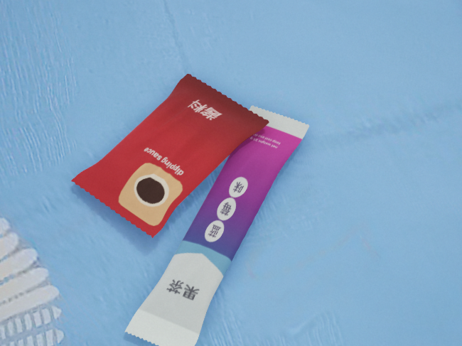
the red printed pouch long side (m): 0.099
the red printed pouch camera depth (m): 0.705
